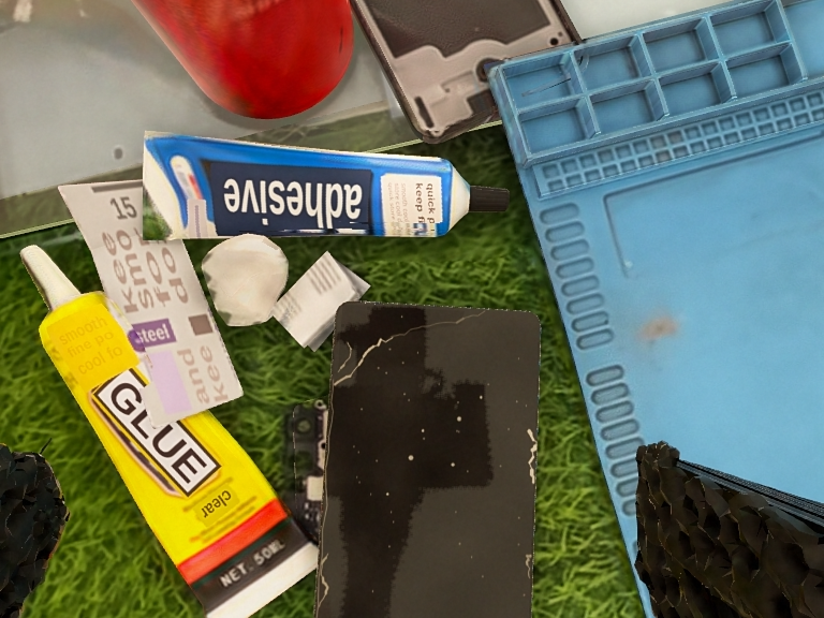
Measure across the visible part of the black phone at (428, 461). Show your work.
Actual size ≈ 7.4 cm
Endpoints: (325, 458), (536, 465)
Size in pixels = √((536 − 325)² + (465 − 458)²) = 211 px
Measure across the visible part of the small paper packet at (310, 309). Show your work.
Actual size ≈ 3.3 cm
Endpoints: (290, 333), (346, 268)
Size in pixels = √((346 − 290)² + (333 − 268)²) = 86 px
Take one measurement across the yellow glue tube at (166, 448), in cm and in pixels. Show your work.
Actual size ≈ 14.5 cm
Endpoints: (33, 266), (274, 597)
Size in pixels = √((274 − 33)² + (597 − 266)²) = 409 px
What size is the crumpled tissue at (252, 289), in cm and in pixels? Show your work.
Actual size ≈ 3.2 cm
Endpoints: (235, 237), (263, 321)
Size in pixels = √((263 − 235)² + (321 − 237)²) = 89 px
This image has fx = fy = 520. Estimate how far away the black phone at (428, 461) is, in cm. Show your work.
Depth = focal length × actual size ÷ size in pixels = 520 × 7.4 ÷ 211 = 18.2 cm
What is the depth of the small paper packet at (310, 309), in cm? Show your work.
Depth = focal length × actual size ÷ size in pixels = 520 × 3.3 ÷ 86 = 20.0 cm
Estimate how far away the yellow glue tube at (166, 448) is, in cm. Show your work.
Depth = focal length × actual size ÷ size in pixels = 520 × 14.5 ÷ 409 = 18.4 cm
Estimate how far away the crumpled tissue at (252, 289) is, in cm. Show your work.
Depth = focal length × actual size ÷ size in pixels = 520 × 3.2 ÷ 89 = 18.7 cm
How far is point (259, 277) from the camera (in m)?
0.19
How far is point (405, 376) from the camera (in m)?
0.18
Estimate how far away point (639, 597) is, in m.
0.19
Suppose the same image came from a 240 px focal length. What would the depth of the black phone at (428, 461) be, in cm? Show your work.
Depth = focal length × actual size ÷ size in pixels = 240 × 7.4 ÷ 211 = 8.4 cm
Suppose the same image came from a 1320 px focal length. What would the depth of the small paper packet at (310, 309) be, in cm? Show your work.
Depth = focal length × actual size ÷ size in pixels = 1320 × 3.3 ÷ 86 = 50.7 cm
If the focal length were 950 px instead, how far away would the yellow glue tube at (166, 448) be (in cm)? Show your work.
Depth = focal length × actual size ÷ size in pixels = 950 × 14.5 ÷ 409 = 33.7 cm
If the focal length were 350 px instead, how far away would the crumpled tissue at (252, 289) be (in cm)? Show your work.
Depth = focal length × actual size ÷ size in pixels = 350 × 3.2 ÷ 89 = 12.6 cm
